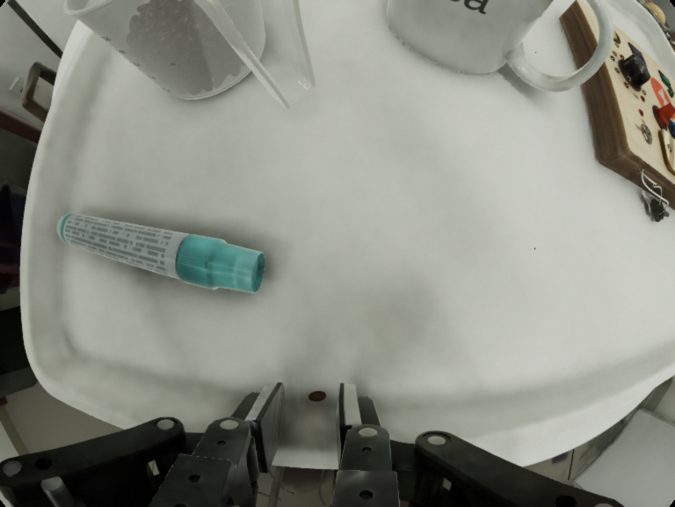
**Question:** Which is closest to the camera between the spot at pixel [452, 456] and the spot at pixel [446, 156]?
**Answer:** The spot at pixel [452, 456]

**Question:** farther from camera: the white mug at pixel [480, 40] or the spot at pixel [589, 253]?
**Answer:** The spot at pixel [589, 253]

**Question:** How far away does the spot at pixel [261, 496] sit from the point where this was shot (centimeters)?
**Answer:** Approximately 80.9 cm

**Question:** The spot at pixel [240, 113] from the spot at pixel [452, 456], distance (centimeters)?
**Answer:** Approximately 16.1 cm

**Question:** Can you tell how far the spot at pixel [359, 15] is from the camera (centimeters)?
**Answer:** Approximately 13.3 cm

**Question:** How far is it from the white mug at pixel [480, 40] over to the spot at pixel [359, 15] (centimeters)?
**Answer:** Approximately 7.7 cm

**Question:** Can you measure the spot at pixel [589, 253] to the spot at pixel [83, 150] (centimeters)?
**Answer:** Approximately 32.5 cm

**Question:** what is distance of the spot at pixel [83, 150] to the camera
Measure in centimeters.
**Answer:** Approximately 12.9 cm

